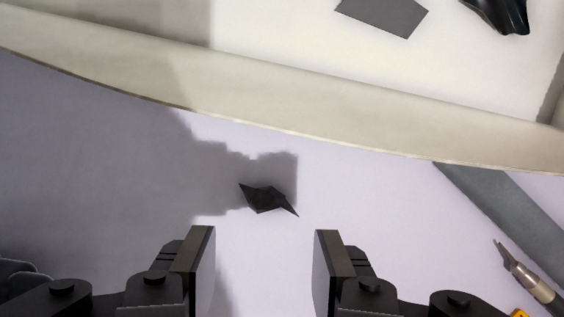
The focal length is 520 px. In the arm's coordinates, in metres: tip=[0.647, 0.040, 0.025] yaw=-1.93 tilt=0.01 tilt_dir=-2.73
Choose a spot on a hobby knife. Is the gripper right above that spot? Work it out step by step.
Hobby knife: at (526, 279)
Where the gripper would land: (265, 185)
Gap right in the picture ≈ 0.126 m
Gap up in the picture ≈ -0.040 m
Picture right, in the arm's axes = (cos(yaw), sin(yaw)) = (cos(-1.93), sin(-1.93)) = (-0.352, -0.936)
Picture up, in the arm's axes = (-sin(yaw), cos(yaw)) = (0.936, -0.352)
Move = gap right × picture right + gap up × picture up = 0.126 × (-0.352, -0.936) + (-0.040) × (0.936, -0.352) = (-0.082, -0.104) m
New position = tip + move = (0.647, 0.040) + (-0.082, -0.104) = (0.565, -0.064) m
Distance to move = √((-0.082)² + (-0.104)²) = 0.132 m
Lined up (within 0.02 m)? 0.132 ≥ 0.02, so no
